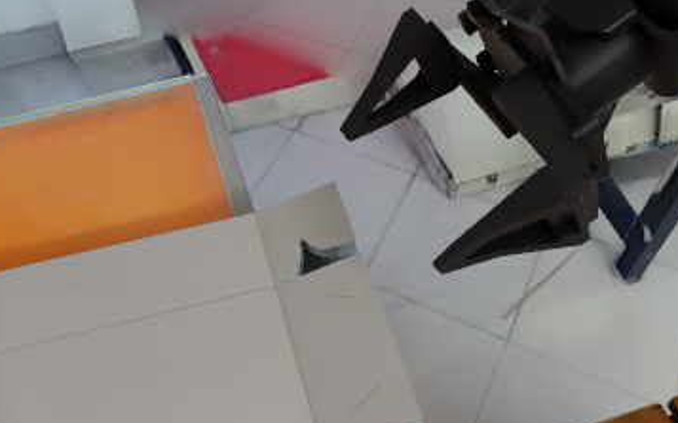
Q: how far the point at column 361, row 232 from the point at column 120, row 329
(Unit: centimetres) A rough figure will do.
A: 116 centimetres
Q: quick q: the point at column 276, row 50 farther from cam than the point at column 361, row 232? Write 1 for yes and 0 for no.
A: 1
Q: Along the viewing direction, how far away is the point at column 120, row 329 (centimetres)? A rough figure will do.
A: 42 centimetres
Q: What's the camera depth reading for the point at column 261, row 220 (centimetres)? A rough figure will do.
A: 47 centimetres
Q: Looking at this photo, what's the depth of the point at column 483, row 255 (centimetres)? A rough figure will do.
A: 39 centimetres
